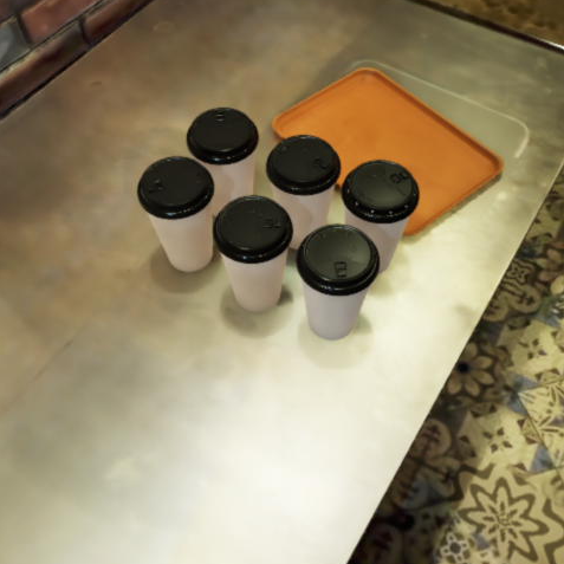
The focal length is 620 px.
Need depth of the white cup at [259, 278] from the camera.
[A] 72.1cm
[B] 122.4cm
A
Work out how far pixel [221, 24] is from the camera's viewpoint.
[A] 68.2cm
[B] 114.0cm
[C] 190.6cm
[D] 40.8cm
B
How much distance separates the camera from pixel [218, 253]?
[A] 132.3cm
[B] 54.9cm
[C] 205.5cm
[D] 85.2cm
D
